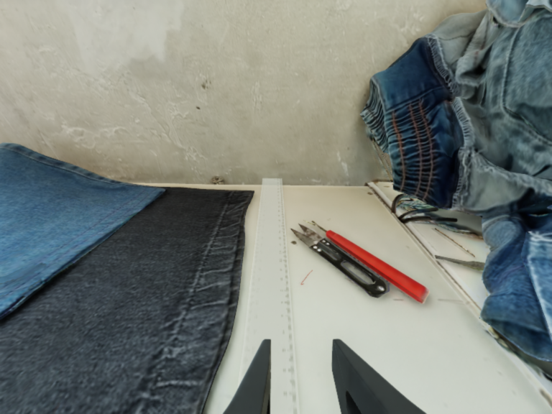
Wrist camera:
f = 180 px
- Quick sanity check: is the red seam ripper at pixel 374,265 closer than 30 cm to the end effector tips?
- yes
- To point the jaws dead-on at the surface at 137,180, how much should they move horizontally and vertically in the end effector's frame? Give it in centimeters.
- left by 25.3 cm / up by 7.8 cm
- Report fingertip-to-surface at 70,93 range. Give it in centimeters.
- 39.6 cm
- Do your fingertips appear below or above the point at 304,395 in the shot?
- above
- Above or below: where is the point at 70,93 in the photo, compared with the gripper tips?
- above
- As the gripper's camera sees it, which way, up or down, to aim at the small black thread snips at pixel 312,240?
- up
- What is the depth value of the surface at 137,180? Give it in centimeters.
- 31.8 cm
